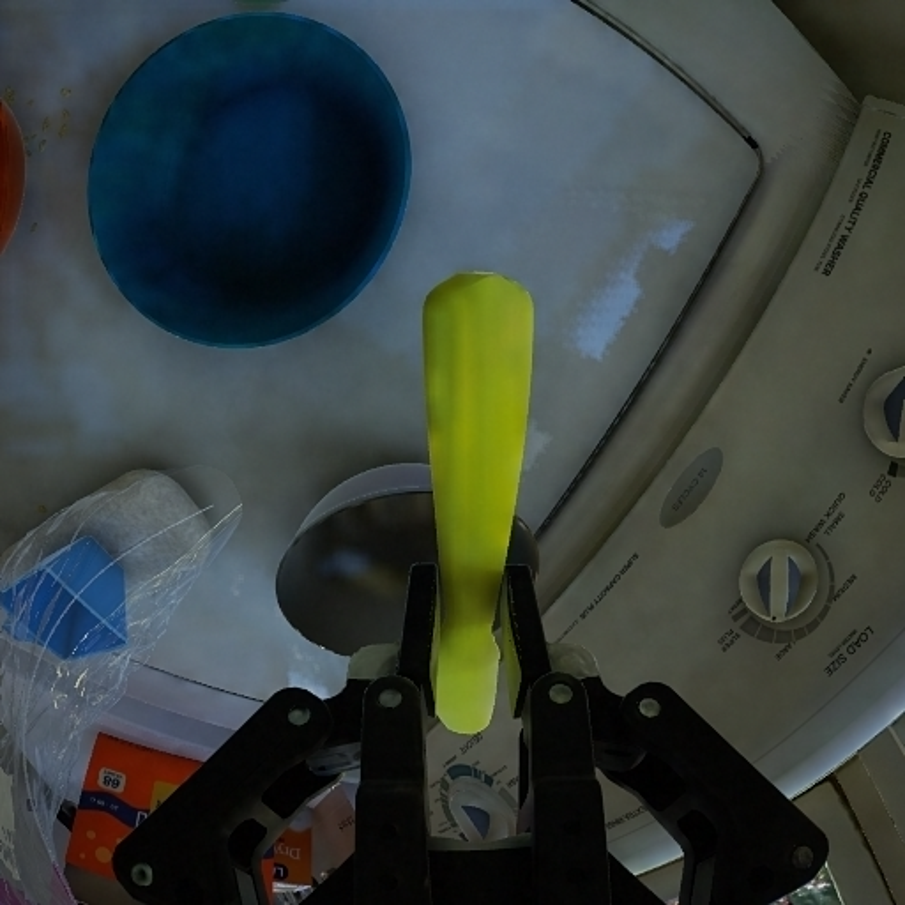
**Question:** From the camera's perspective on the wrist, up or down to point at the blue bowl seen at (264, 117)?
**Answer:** up

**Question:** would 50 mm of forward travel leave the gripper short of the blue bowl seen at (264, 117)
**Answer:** yes

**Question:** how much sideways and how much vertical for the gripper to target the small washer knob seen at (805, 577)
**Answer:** right 152 mm, then down 30 mm

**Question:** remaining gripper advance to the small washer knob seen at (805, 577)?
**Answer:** around 19 mm

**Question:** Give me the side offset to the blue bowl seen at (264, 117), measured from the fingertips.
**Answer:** left 76 mm

